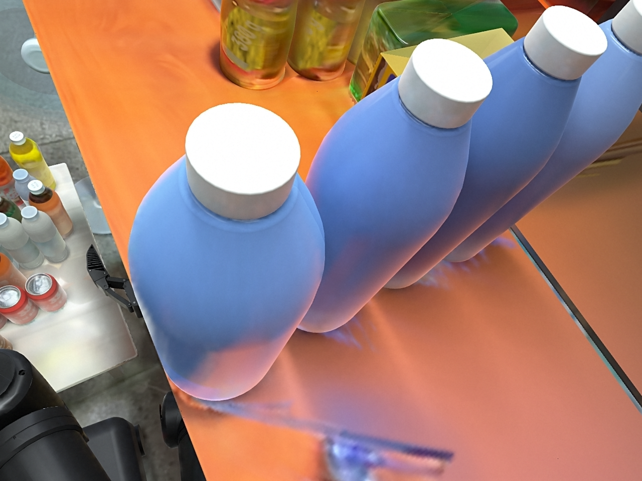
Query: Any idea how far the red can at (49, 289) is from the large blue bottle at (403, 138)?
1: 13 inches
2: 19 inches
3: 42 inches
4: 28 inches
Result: 3
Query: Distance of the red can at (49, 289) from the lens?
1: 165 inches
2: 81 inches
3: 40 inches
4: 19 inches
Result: 3
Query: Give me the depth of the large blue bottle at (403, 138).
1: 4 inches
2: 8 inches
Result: 2
